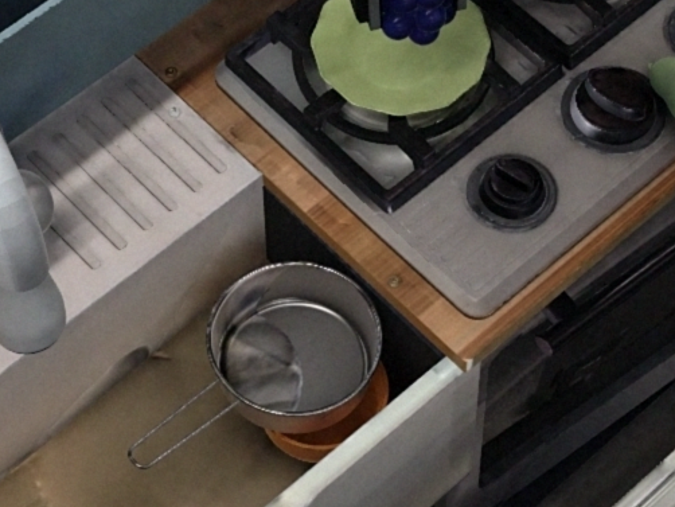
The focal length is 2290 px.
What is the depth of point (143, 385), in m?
1.307
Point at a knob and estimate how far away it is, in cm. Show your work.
Position in the image: (593, 110)
Opposite edges: (570, 106), (656, 106)
Apparent span = 656 - 570 = 86 px
True span ≈ 4.7 cm
Depth = focal length * true span / apparent span = 2290 * 4.7 / 86 = 125.2 cm
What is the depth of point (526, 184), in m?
1.224
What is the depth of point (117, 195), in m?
1.265
